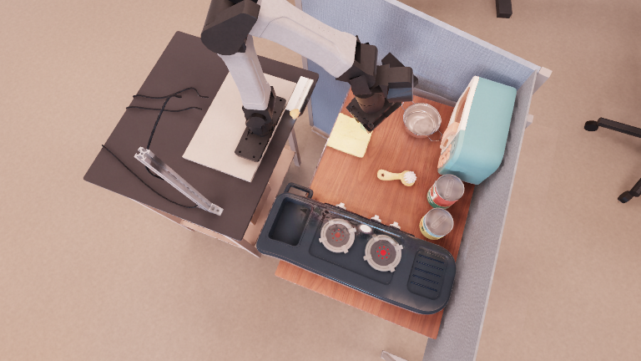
What's the camera depth reading for the tomato sauce can at <435, 200> (m)? Roughly is fine.
=> 0.8 meters.
How far is point <123, 101> from where the picture was taken (m)? Roughly is fine.
=> 1.9 meters.
From the camera's point of view, is the silver pot at <429, 123> or the dark blue toy stove at <416, 276> farther away?
=> The silver pot.
Guess how far the yellow brush at <408, 181> is from the lens. Report lengths in m. Roughly is fine.
=> 0.9 meters.
Length of the straight line joining the yellow brush at <408, 181> and the yellow cloth at <345, 139> (m)? Roughly is fine.
=> 0.2 meters.
Estimate the distance between the camera and point <553, 85>. Report lengths in m. Roughly is fine.
=> 1.8 meters.
how far between the dark blue toy stove at <416, 276> and the silver pot at <429, 123>
Report lengths in m. Roughly is fine.
=> 0.4 meters.
